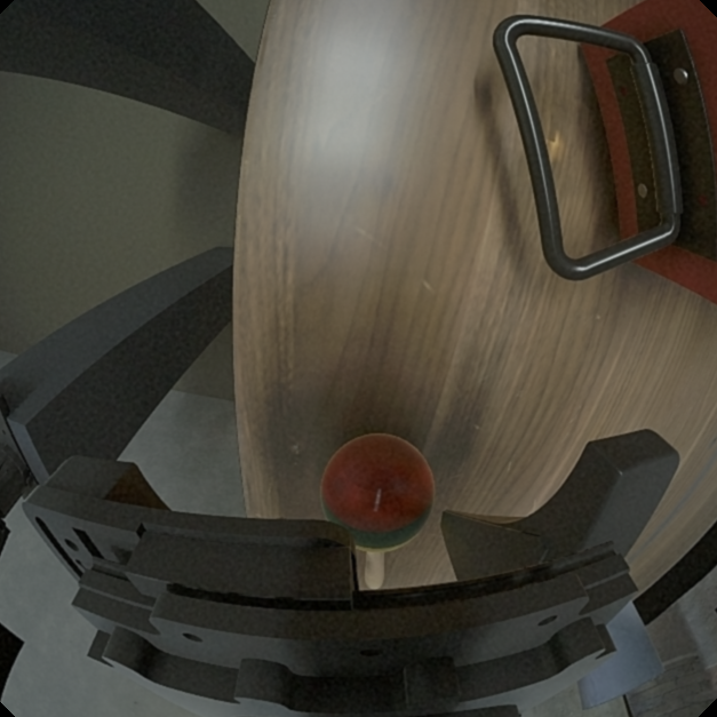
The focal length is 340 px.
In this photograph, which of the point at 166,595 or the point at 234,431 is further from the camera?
the point at 234,431

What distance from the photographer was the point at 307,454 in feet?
0.638

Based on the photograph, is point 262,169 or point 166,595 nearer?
point 166,595

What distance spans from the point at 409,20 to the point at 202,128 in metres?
1.012

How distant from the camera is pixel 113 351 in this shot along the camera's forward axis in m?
0.348

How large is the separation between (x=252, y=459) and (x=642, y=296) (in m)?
0.253

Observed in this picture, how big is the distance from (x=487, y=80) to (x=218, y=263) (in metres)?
0.772

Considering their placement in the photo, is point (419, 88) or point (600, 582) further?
point (419, 88)

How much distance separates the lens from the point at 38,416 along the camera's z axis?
219 millimetres

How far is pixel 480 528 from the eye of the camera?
3.91 inches

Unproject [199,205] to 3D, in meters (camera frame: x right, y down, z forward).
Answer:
(-0.489, -0.472, 0.901)

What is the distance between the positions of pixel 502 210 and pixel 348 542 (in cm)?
14.4

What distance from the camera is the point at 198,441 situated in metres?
0.993

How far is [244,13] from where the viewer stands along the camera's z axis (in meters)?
0.608

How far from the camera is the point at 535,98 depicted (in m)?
0.106

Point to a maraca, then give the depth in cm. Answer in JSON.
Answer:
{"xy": [377, 503], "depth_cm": 13.7}

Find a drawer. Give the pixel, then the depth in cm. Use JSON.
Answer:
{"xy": [659, 121], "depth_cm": 6.4}

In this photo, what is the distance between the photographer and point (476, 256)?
142 mm

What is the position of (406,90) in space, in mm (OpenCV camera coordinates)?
(20, -110, 109)
